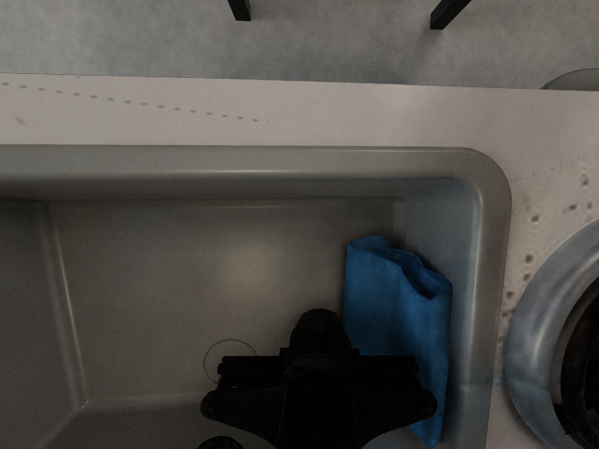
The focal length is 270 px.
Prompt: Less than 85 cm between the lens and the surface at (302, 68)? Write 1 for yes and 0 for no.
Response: 1

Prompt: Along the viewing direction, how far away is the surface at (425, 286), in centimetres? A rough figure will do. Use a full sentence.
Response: The estimated depth of the surface at (425, 286) from the camera is 14 cm.

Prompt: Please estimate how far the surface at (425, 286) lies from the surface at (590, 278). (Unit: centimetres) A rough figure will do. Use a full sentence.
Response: The distance of the surface at (425, 286) from the surface at (590, 278) is about 6 cm.

